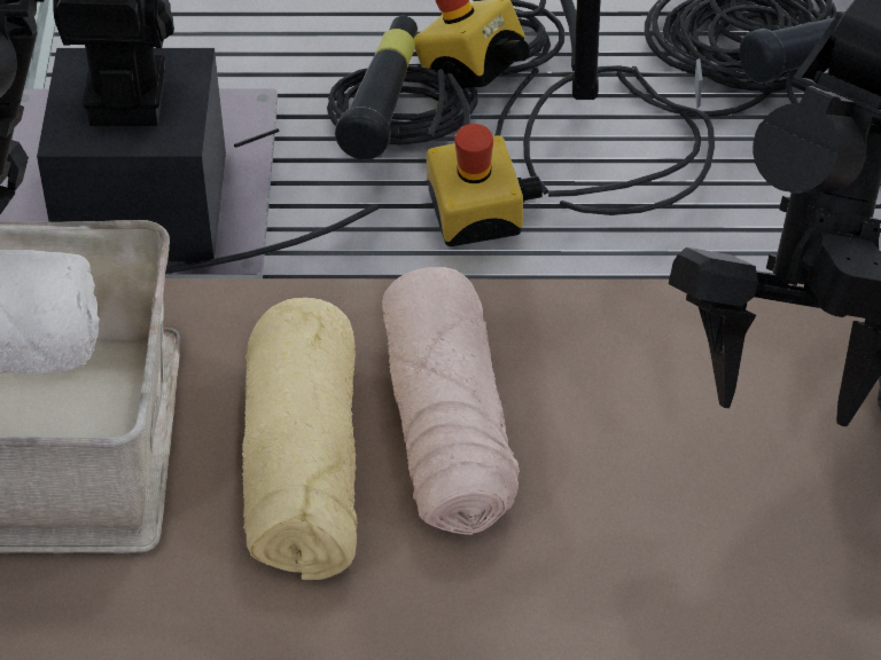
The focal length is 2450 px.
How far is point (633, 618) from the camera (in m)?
1.737
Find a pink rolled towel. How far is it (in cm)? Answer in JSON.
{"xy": [455, 354], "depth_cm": 180.7}
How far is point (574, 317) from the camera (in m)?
1.936
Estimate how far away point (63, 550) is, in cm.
178.0
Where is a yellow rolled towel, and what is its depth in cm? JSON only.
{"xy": [314, 500], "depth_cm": 171.8}
